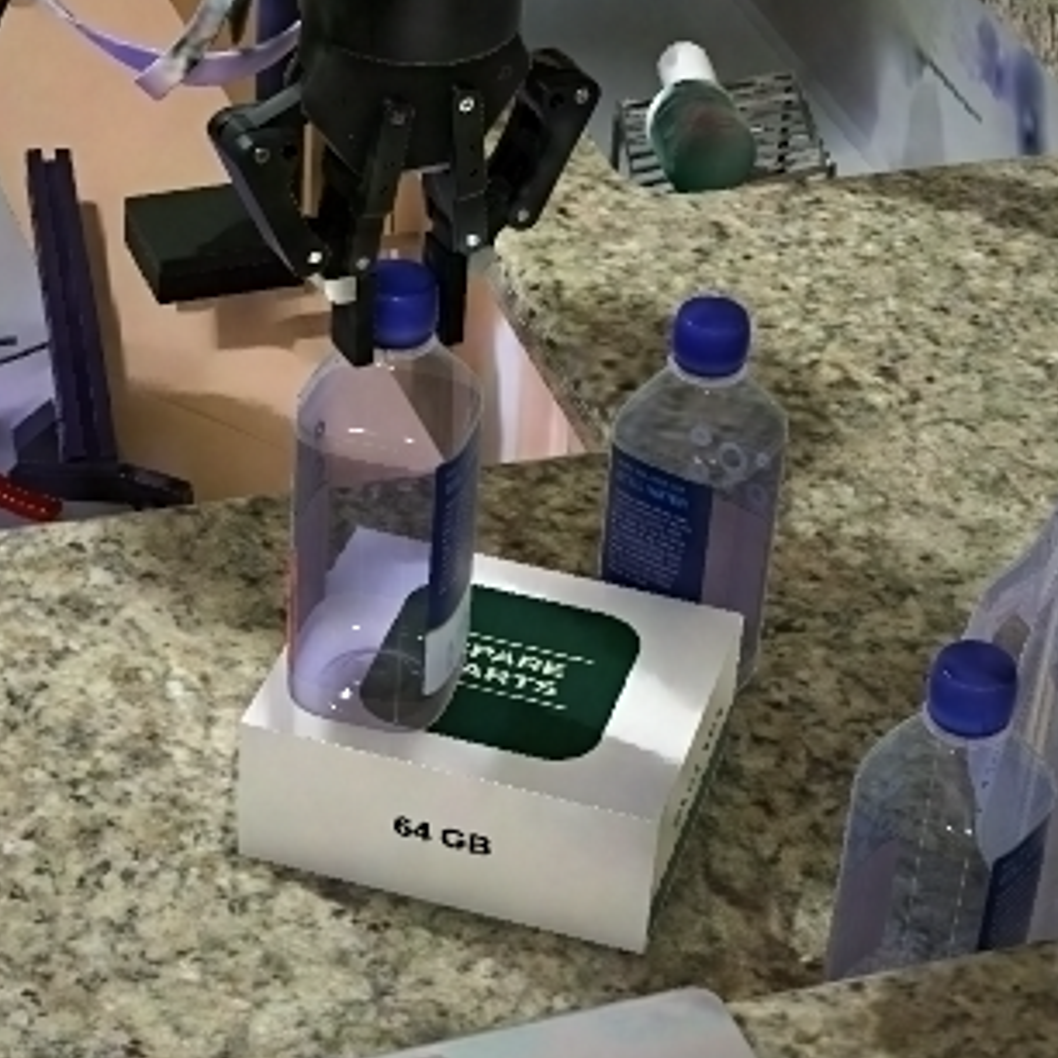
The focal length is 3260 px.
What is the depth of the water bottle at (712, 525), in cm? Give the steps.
Real size: about 7.0 cm
Edge pixels: (605, 512), (774, 533)
Apparent size = sqrt((774 - 605)^2 + (533 - 512)^2) = 170 px
Distance = focal length * real size / apparent size = 3260 * 7.0 / 170 = 134.2 cm
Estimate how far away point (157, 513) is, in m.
1.439
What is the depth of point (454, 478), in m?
1.153
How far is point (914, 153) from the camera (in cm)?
216.7
